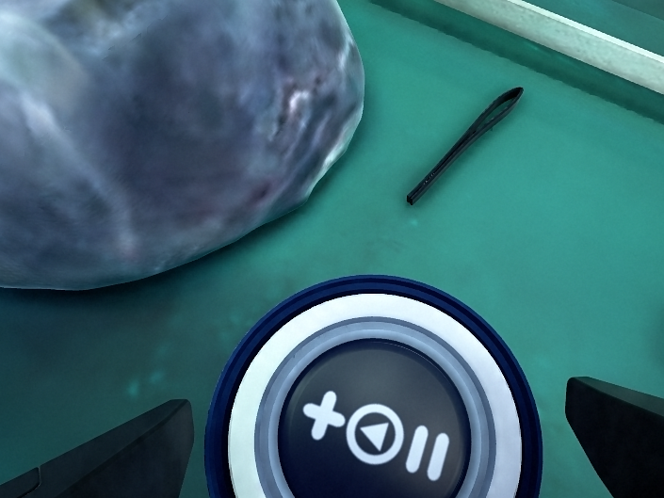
From the current fingertip position, the spot at (588,220) is reached by moving 12.1 centimetres to the right, 2.9 centimetres up and 13.6 centimetres forward.
To line up with the spot at (321,392), the gripper must shift left.
The approach depth from the fingertips to the spot at (321,392) is about 1.0 centimetres.
Looking down the gripper's axis, the fingertips are behind the spot at (661,293) by 11.6 centimetres.
The spot at (661,293) is positioned to the gripper's right.
